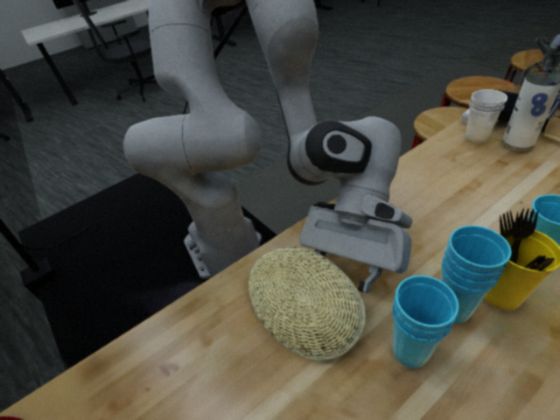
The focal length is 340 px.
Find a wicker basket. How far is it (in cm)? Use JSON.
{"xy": [252, 284], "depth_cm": 61.3}
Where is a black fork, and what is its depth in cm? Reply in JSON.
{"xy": [508, 234], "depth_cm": 52.3}
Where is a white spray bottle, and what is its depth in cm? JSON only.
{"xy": [535, 90], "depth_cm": 76.2}
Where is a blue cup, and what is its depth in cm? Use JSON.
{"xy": [491, 256], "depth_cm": 49.9}
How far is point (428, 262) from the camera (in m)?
0.659
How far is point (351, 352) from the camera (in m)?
0.553
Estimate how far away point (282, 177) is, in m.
2.488
